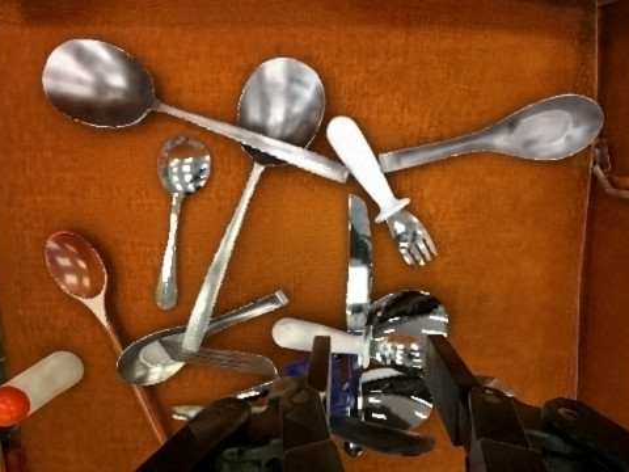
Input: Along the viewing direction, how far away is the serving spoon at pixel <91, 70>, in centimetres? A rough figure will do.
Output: 25 centimetres
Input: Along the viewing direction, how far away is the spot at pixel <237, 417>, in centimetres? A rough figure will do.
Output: 8 centimetres
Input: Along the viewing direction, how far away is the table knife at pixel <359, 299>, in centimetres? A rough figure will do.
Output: 24 centimetres
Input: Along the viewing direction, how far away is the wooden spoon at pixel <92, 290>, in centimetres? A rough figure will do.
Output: 28 centimetres
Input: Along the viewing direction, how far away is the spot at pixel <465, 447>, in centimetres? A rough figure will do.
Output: 9 centimetres
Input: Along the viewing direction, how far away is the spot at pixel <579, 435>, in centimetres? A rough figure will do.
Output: 7 centimetres
